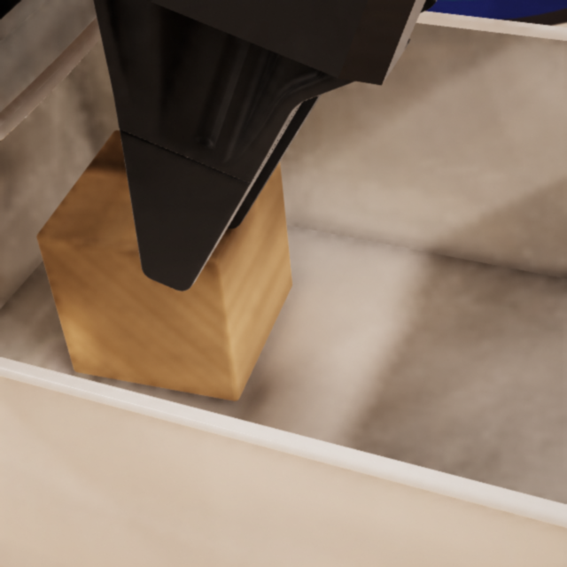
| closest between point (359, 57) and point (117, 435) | point (359, 57) |
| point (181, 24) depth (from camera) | 0.219 m |
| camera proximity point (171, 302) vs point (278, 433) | point (278, 433) |
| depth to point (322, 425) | 0.308 m |
